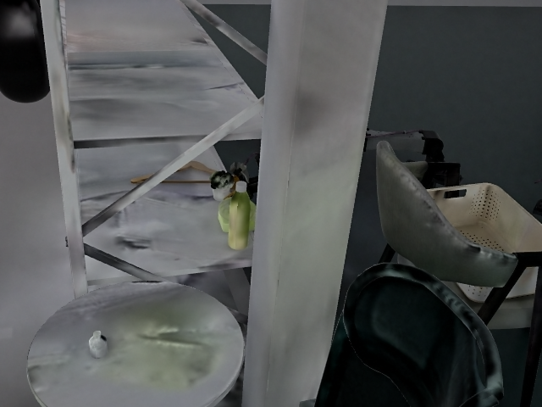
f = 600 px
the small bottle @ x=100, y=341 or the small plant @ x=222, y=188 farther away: small plant
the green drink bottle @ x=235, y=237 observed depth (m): 1.9
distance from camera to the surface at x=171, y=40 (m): 2.4
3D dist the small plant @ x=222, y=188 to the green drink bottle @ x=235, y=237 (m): 0.3
